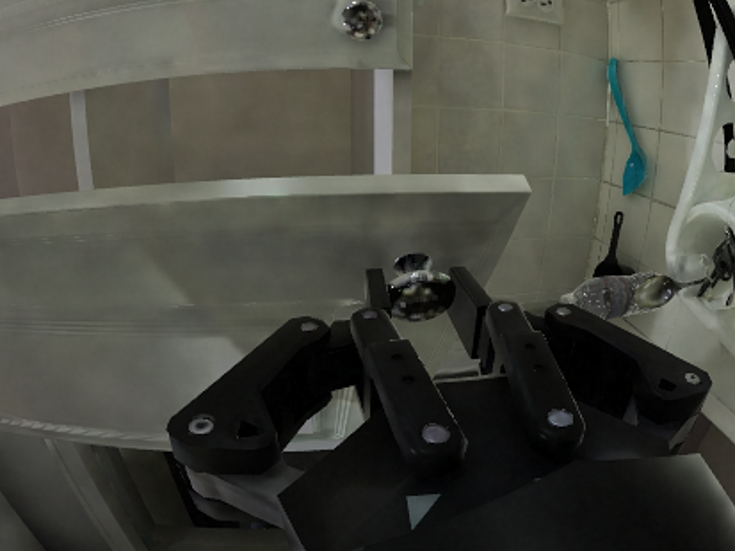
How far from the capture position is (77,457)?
2.513 feet

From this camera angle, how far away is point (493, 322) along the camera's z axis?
121 millimetres

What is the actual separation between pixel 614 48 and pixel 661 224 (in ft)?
1.043

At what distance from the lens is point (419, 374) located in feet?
0.301

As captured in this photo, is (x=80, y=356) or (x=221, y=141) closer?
(x=80, y=356)

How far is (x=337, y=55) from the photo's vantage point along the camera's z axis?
0.284 m

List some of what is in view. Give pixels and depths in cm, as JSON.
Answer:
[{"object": "blue plastic spoon", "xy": [634, 162], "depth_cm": 59.3}, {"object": "black kitchen utensil", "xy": [728, 23], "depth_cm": 25.9}]

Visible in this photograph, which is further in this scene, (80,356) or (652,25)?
(652,25)

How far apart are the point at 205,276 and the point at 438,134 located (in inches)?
21.03

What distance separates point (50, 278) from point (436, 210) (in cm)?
16.7

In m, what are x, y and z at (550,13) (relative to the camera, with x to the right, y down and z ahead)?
(0.309, -0.421, 0.556)

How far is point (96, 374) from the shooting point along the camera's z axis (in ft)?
0.764

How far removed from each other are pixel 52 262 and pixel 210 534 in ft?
4.449

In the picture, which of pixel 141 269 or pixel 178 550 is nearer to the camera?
pixel 141 269

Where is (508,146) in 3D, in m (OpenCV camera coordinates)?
(0.232, -0.206, 0.643)

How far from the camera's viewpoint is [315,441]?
39.9 cm

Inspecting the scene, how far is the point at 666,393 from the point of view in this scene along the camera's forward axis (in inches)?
3.25

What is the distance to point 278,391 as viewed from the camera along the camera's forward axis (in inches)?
4.00
